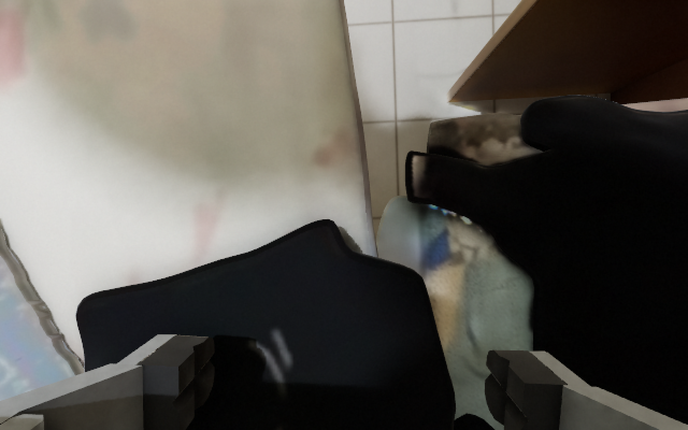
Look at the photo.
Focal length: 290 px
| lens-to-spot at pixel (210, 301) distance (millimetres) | 105 |
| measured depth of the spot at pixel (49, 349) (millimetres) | 120 |
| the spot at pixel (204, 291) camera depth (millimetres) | 107 |
